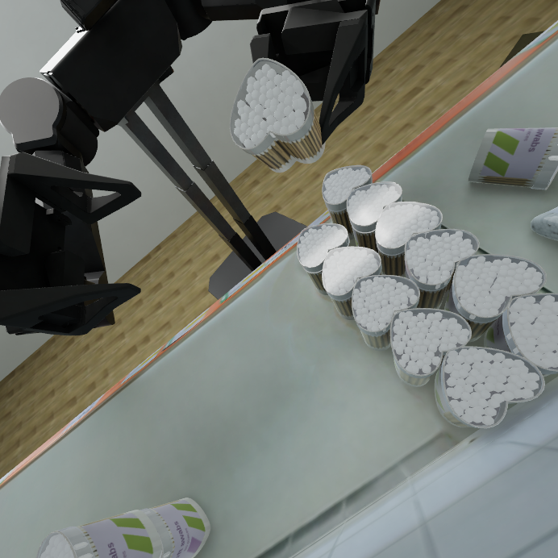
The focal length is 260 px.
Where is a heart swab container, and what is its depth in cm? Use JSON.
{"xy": [301, 147], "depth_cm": 21.8}
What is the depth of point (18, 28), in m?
1.244
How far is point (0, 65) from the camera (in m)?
1.292
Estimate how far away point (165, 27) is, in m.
0.532
